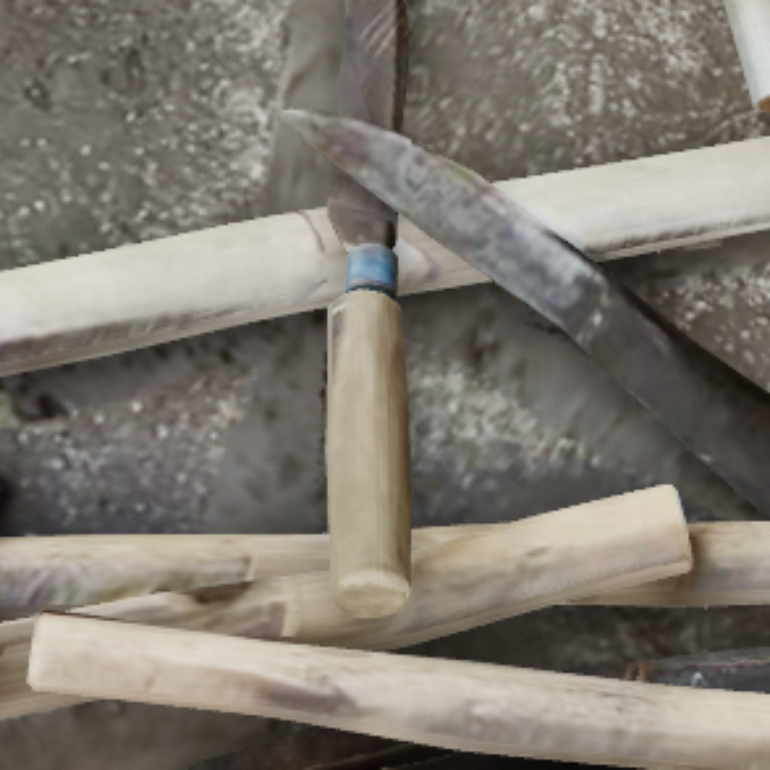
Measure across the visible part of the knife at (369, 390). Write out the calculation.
True span: about 3.4 cm
Edges: (327, 390), (408, 390)
Span in pixels = 408 - 327 = 81 px
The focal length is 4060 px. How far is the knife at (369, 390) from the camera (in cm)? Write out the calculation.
Distance = focal length * true span / span in pixels = 4060 * 3.4 / 81 = 170.4 cm
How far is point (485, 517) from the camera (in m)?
1.787
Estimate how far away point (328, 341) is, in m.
1.734
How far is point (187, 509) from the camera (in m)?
1.786
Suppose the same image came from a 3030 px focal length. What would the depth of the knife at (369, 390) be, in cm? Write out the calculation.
Distance = focal length * true span / span in pixels = 3030 * 3.4 / 81 = 127.2 cm
